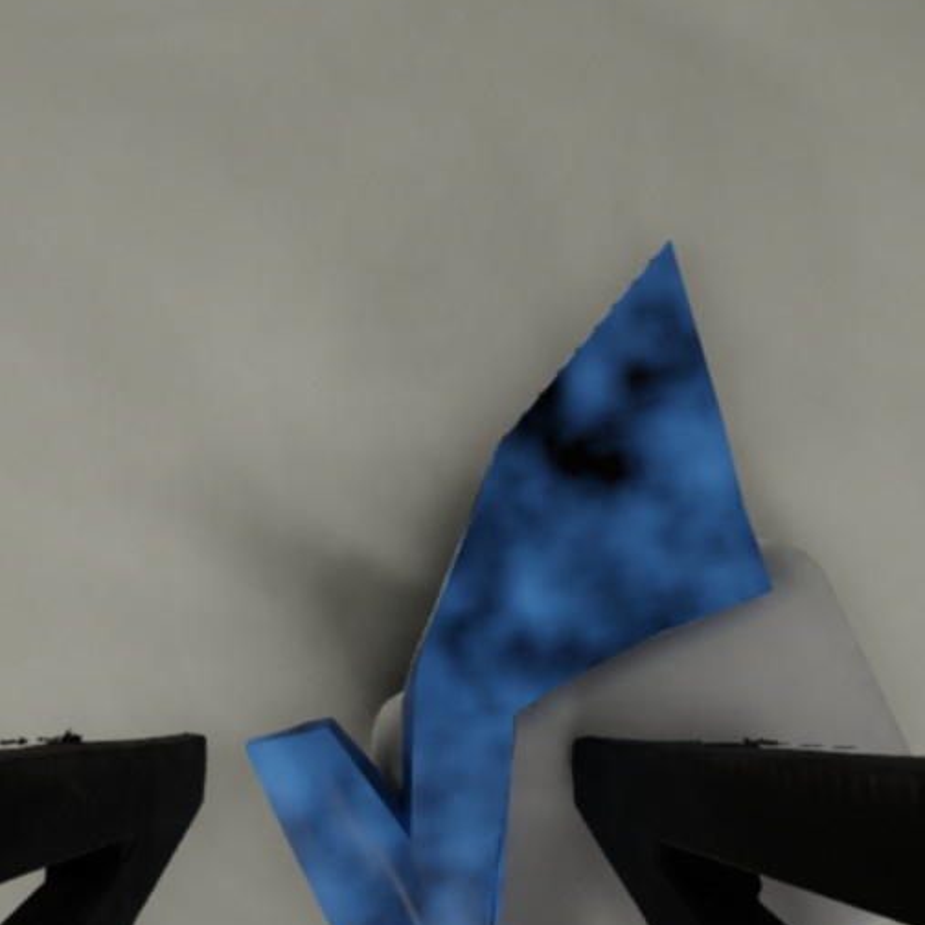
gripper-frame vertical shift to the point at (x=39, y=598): up 2.0 cm
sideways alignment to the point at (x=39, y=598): left 8.1 cm
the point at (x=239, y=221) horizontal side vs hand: left
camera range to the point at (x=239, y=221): 14.0 cm
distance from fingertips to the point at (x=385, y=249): 10.8 cm
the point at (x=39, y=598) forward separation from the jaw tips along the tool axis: 4.1 cm
